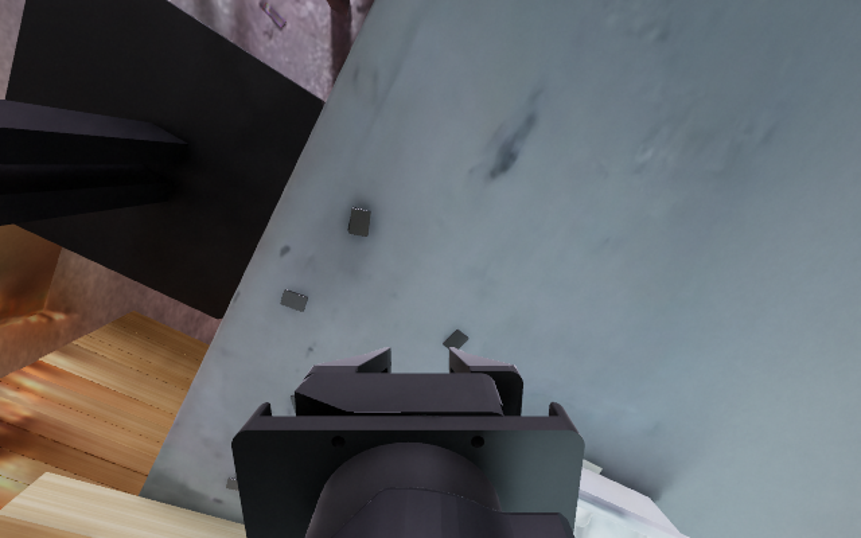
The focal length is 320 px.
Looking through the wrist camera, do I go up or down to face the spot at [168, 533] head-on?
Down
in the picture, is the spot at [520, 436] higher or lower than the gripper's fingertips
Lower
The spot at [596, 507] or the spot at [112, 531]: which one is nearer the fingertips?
The spot at [596, 507]
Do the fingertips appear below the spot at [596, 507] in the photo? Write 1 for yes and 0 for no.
0
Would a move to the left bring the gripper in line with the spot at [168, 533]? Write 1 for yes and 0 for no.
1
